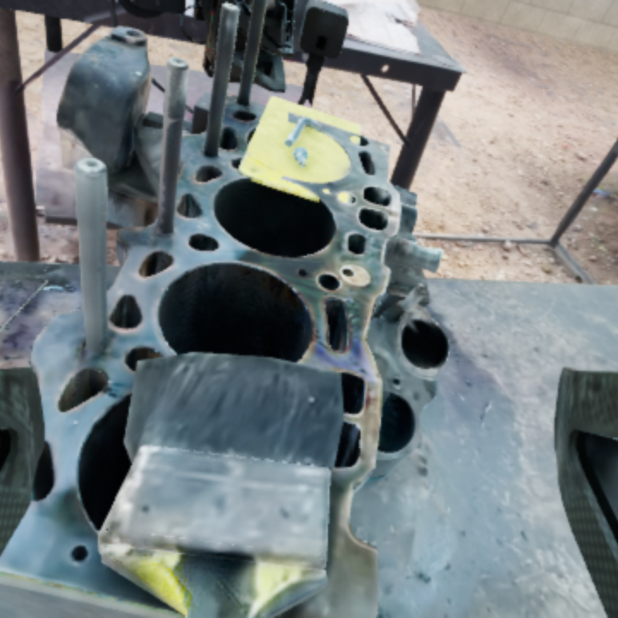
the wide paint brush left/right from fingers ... 3.0 cm left.
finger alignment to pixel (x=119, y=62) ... 16.0 cm left, then 11.3 cm up.
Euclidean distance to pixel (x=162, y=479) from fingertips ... 12.0 cm.
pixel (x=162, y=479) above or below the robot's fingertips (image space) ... Below.
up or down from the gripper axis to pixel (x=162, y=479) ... Down.
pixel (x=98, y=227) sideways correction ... 7.4 cm left.
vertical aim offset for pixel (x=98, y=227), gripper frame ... 1.7 cm up.
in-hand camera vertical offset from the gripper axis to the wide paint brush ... 7.5 cm down.
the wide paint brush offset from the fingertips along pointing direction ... 8.3 cm.
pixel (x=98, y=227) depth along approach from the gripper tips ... 10.7 cm.
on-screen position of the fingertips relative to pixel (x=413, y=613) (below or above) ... Above.
